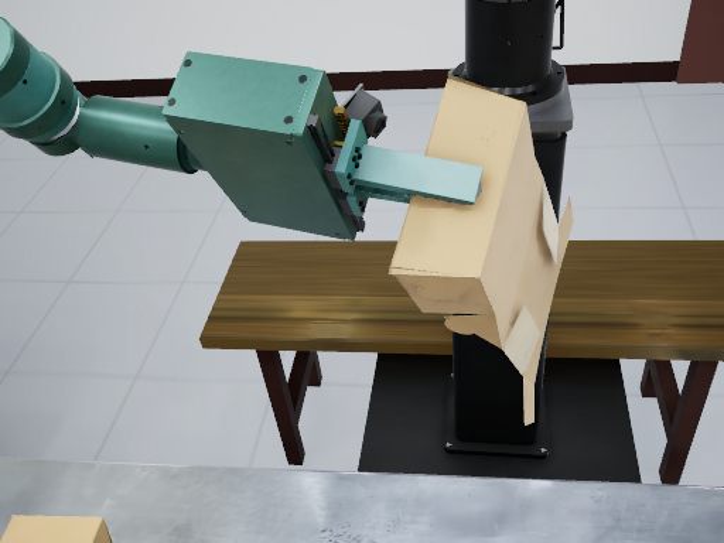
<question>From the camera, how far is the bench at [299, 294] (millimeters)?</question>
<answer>Roughly 1466 mm</answer>
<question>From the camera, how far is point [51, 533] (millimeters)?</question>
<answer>Roughly 633 mm</answer>
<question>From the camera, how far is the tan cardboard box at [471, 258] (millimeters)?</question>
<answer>Roughly 413 mm</answer>
